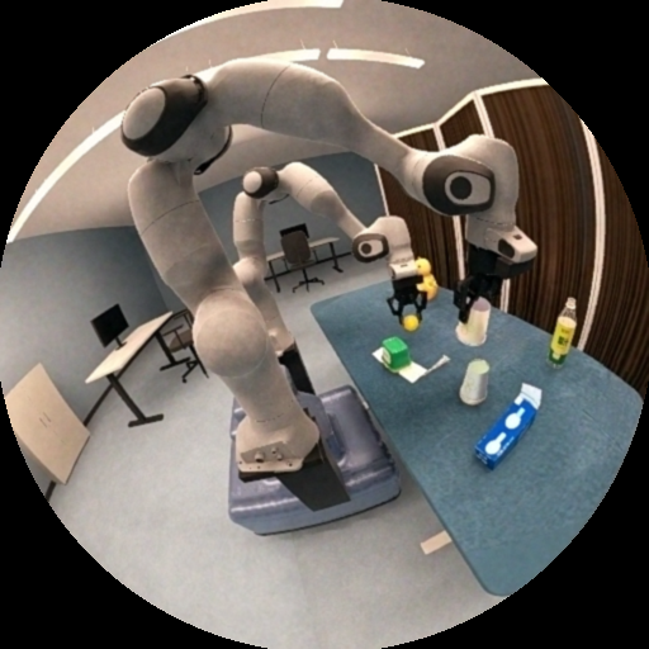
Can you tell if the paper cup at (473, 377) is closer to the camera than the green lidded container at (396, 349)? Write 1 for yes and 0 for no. 1
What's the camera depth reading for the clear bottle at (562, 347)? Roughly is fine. 0.38 m
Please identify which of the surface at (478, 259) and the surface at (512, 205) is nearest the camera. The surface at (512, 205)
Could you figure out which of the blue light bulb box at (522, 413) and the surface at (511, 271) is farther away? The blue light bulb box at (522, 413)
